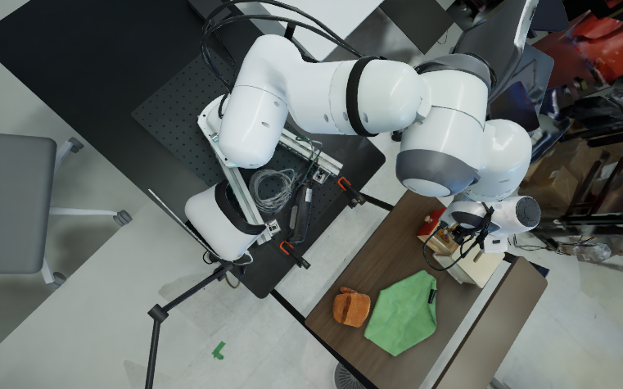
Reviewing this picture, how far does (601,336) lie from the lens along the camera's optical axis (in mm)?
2201

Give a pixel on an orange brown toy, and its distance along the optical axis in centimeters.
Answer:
(347, 305), 105.8 centimeters

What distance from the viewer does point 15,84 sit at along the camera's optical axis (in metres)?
1.558

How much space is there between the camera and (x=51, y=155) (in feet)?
3.781

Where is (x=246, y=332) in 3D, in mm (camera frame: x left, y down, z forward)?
(325, 683, 1686)

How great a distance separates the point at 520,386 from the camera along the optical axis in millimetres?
2022

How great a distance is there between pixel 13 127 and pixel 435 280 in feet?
6.286

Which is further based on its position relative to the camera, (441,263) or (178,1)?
(441,263)

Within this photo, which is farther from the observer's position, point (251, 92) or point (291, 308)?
point (291, 308)

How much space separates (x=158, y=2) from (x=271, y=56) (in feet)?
2.204

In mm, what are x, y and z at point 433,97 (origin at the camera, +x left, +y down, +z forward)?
(-170, -136, 473)

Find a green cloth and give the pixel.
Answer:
(410, 304)

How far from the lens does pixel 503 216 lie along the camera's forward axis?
0.764m

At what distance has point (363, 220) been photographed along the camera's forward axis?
1892 millimetres

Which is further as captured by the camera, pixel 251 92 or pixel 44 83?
pixel 44 83

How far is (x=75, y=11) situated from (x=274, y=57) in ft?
2.511

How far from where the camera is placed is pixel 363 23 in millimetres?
2020

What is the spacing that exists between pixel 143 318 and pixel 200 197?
1.087 metres

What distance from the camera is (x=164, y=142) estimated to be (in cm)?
95.9
